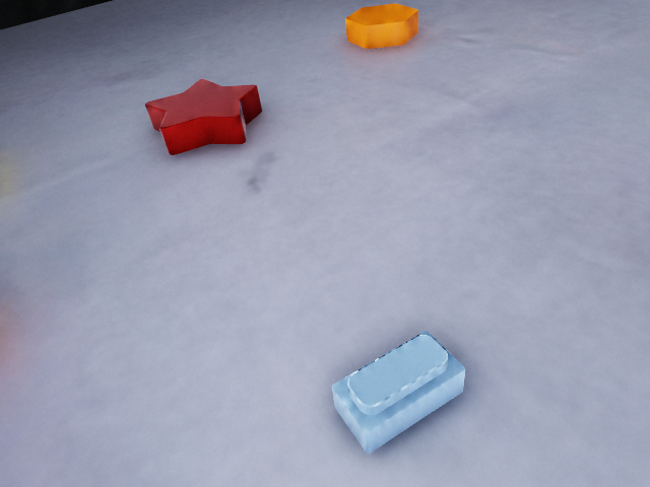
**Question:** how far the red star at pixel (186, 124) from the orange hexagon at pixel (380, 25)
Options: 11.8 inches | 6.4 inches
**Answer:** 6.4 inches

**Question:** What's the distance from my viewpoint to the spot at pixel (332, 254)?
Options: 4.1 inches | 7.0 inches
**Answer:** 7.0 inches

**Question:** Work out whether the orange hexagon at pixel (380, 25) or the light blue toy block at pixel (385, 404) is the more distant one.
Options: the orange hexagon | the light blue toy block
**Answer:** the orange hexagon

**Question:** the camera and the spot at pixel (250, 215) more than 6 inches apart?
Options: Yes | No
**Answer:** Yes

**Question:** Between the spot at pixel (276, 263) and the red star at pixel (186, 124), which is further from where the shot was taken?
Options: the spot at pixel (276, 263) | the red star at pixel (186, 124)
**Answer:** the red star at pixel (186, 124)

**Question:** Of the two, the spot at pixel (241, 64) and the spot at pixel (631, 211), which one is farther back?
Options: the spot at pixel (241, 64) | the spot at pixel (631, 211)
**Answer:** the spot at pixel (241, 64)

